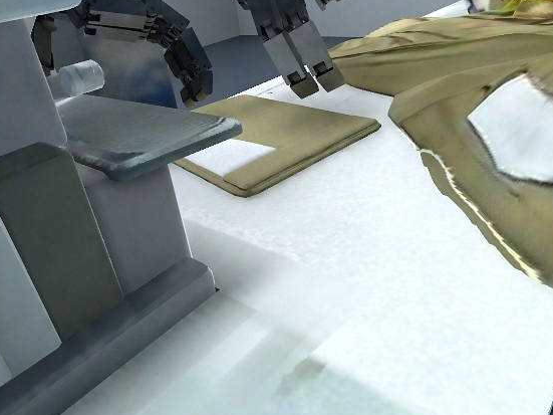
Query: How far back from the surface at x=510, y=149 is the surface at x=125, y=9 along the optical axis? Roughly is fine.
Result: Around 11 cm
Query: Estimate depth: the surface at x=67, y=198. Roughly is fine.
Result: Around 24 cm
Query: Which is nearer to the camera, would you say: the surface at x=130, y=327 or the surface at x=551, y=106?
Result: The surface at x=130, y=327
Query: The surface at x=33, y=272 further away than the surface at x=53, y=33? Answer yes or no.
Result: No
Query: How far is the surface at x=551, y=106 from the surface at x=53, y=33? Roughly is fine.
Result: Around 70 cm
Query: Could you tell me how far apart the surface at x=67, y=198 and the surface at x=510, y=149 really are? Roughly is fine.
Result: Around 31 cm
Query: Calculate the distance from the surface at x=125, y=9 to the surface at x=33, y=272. Roughly is fine.
Result: Around 33 cm
